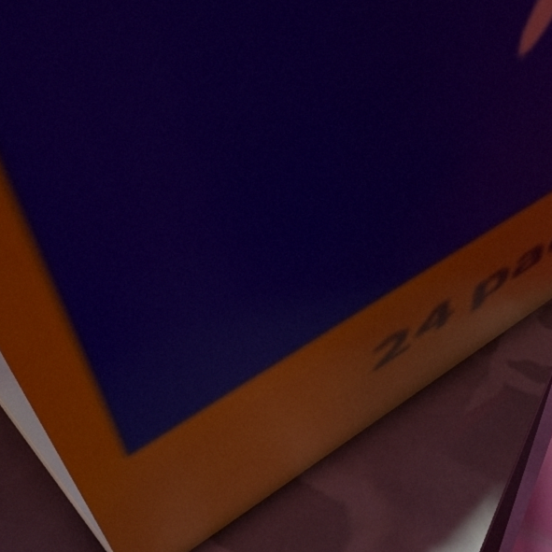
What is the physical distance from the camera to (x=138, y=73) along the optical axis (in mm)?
86

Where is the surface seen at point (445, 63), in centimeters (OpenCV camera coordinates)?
(2.6, -3.2, 11.7)

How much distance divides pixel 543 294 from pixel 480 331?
0.023 metres

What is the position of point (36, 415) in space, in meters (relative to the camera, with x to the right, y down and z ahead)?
(-0.034, 0.020, 0.103)

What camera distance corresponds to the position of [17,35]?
0.248ft

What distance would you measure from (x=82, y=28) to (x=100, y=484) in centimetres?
7.2

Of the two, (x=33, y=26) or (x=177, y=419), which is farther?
(x=177, y=419)

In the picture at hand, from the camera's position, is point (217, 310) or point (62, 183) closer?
point (62, 183)

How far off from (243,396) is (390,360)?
0.131 ft

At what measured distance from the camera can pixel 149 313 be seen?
0.106m

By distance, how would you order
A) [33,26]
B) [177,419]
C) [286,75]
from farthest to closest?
[177,419] → [286,75] → [33,26]

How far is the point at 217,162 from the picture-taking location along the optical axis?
0.100m

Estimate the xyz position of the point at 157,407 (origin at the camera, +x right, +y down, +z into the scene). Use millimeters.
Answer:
(-19, 21, 118)

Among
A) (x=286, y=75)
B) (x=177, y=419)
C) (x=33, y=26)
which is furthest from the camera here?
(x=177, y=419)

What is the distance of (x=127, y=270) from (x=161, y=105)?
23 mm

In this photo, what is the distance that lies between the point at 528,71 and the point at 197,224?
0.067m

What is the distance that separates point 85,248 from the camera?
94 millimetres

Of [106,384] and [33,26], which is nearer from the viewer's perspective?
[33,26]

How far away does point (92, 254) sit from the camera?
0.311 feet

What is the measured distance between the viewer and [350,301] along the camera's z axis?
13.6cm

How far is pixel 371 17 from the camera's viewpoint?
103mm

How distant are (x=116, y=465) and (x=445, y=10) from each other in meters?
0.086

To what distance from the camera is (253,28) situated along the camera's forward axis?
0.304 ft
